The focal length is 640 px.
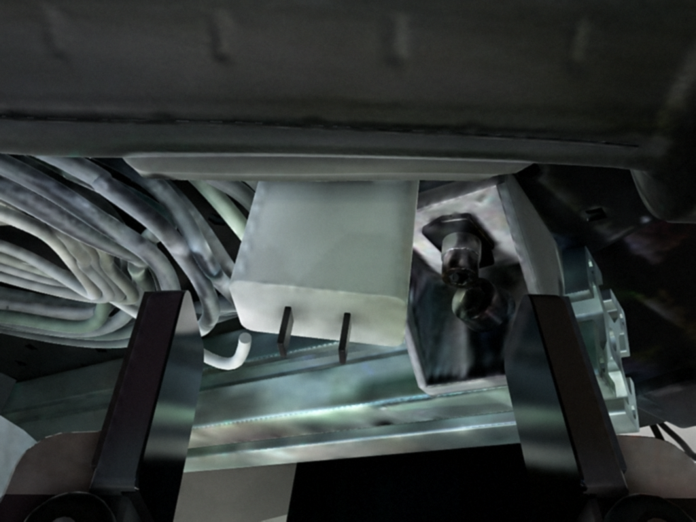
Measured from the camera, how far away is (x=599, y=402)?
0.319ft

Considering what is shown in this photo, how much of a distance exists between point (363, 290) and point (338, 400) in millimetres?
79

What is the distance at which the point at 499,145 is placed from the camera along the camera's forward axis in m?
0.094

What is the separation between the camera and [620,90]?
0.274 feet

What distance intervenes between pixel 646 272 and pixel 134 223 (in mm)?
163

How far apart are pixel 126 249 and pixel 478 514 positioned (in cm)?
14.4

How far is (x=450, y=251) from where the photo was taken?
0.543ft

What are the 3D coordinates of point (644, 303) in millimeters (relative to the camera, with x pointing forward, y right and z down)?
(218, 101, 15)

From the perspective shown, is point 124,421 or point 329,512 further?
point 329,512

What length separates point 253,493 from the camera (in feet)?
1.628

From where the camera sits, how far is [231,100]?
0.291 ft

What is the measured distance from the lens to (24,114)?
0.093 meters

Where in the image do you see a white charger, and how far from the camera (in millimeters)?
(308, 275), 129 millimeters

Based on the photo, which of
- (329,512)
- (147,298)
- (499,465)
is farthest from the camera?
(329,512)

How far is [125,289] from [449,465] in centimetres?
12.5

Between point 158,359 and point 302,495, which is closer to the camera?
point 158,359

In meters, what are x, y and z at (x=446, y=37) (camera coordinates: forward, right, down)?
(0.079, 0.012, -0.028)

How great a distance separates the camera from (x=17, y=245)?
0.720 ft
